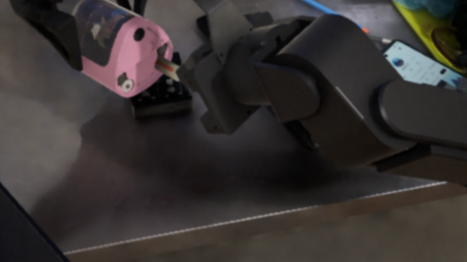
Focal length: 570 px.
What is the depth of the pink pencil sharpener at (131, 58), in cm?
54.9
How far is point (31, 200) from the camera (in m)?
0.574
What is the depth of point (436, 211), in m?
1.454
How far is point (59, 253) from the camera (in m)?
0.172
